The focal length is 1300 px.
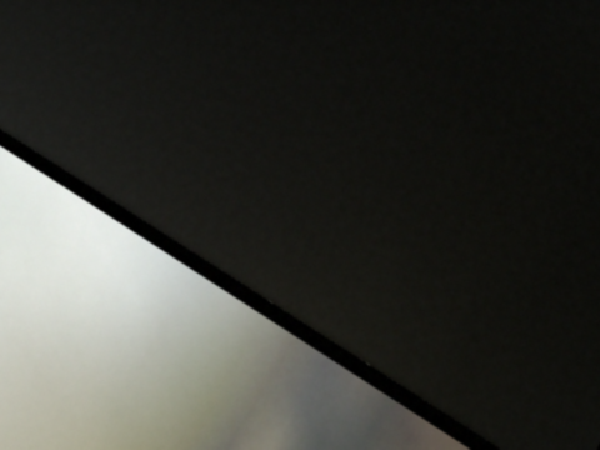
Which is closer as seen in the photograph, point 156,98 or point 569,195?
point 569,195

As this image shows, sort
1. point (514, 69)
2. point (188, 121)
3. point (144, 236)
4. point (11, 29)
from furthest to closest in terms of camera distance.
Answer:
point (144, 236) → point (11, 29) → point (188, 121) → point (514, 69)

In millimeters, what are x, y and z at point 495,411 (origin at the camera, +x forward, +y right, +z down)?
(3602, 545, 521)

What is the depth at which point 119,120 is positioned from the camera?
12.668 ft

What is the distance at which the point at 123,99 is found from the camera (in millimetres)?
3770

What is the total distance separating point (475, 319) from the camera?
11.081ft

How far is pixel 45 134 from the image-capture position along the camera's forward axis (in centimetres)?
420.8

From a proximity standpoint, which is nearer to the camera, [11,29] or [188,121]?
[188,121]

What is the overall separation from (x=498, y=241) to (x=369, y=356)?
2.787ft

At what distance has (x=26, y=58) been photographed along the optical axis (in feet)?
13.010

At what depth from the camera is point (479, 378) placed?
3544mm

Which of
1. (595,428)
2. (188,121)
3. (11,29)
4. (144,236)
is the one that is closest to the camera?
(595,428)

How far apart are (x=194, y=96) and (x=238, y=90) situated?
19.3 cm

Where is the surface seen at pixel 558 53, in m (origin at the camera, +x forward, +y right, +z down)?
(2.605, 0.521, -0.347)

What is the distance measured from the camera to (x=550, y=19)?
256.1 centimetres

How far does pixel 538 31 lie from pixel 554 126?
238mm

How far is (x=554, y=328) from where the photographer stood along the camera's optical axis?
319.2 centimetres

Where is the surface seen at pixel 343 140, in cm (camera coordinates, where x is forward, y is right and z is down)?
(324.0, 10.8, -21.1)

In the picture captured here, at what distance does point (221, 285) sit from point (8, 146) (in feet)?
3.040

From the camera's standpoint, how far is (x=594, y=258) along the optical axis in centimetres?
293.3

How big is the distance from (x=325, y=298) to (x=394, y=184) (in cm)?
65.7

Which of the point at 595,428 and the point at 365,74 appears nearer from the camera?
the point at 365,74

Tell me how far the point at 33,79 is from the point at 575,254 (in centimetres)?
187.4
